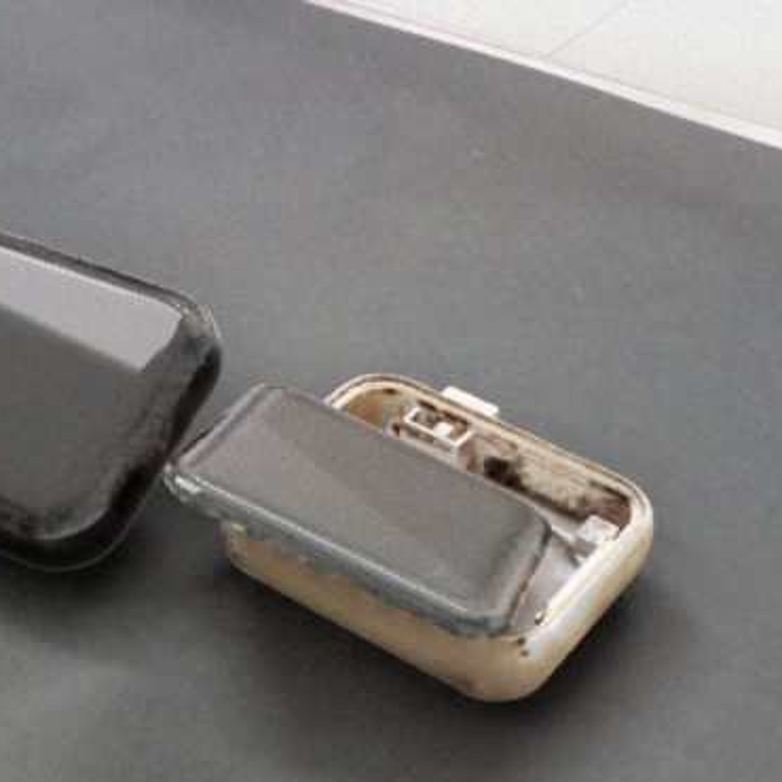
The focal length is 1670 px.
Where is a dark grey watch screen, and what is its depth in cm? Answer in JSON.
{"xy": [358, 512], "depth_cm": 16.8}
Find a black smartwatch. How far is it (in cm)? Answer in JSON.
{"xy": [41, 411], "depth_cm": 17.9}
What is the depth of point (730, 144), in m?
0.27
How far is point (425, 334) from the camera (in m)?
0.22
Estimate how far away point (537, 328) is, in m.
0.22
